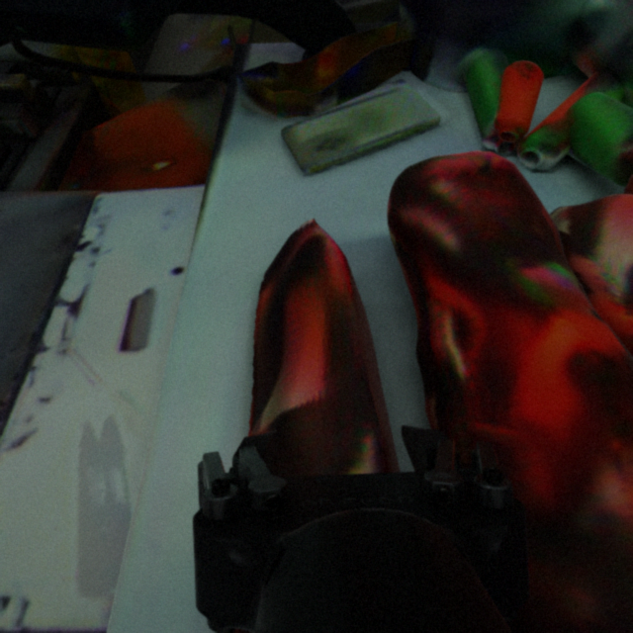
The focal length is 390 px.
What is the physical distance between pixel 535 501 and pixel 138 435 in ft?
0.956

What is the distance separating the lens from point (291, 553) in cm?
8.0

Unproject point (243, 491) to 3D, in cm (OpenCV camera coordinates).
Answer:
(-2.3, 5.6, 12.5)

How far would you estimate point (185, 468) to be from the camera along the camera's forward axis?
291 millimetres

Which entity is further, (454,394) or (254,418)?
(254,418)

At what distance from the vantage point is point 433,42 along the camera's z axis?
508mm

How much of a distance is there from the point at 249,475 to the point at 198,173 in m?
0.544

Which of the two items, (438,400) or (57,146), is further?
(57,146)

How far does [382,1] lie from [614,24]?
134.9cm

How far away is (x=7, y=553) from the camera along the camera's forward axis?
287 millimetres

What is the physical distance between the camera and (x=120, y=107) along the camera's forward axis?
633 mm

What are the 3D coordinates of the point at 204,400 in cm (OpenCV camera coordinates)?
(-9.1, 6.8, 31.7)

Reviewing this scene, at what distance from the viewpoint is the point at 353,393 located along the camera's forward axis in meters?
0.234

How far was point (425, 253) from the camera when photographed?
0.918 ft

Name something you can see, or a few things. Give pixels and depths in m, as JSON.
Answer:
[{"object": "spool", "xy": [552, 145], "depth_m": 0.421}, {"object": "orange cylinder", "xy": [523, 94], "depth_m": 0.423}, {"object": "pale green slab", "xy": [382, 121], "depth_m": 0.482}]

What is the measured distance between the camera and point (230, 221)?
417 millimetres

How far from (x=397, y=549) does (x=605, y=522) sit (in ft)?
0.561

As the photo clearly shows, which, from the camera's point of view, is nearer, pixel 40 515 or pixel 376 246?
pixel 40 515
